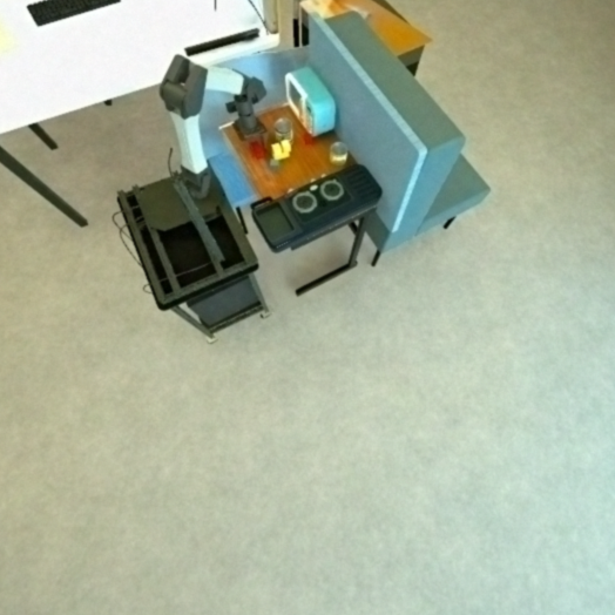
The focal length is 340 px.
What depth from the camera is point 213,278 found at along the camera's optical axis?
3.792 feet

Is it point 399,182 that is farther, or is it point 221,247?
point 221,247

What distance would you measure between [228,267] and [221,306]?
352 millimetres

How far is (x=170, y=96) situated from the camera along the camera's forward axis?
0.884 meters

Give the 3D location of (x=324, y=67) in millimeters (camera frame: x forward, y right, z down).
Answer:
(1161, 63, -880)

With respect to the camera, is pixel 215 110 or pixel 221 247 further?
pixel 215 110

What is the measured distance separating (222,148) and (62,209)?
0.920 meters

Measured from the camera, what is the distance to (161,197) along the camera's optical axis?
3.938 ft

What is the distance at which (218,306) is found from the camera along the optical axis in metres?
1.486

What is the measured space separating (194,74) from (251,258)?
0.539 metres

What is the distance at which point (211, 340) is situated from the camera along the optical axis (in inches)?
67.37

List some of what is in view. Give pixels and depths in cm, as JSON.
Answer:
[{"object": "computer keyboard", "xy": [46, 12], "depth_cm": 143.5}, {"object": "toy stove", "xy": [342, 202], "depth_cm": 118.1}]

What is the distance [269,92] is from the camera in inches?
56.41

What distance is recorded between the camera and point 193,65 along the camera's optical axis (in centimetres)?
88.0

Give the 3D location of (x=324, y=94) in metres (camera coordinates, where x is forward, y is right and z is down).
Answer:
(1.185, 0.064, -0.793)

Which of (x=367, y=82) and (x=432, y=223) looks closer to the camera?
(x=367, y=82)

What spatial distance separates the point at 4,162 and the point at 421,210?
1.755 meters

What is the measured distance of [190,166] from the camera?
1074 mm
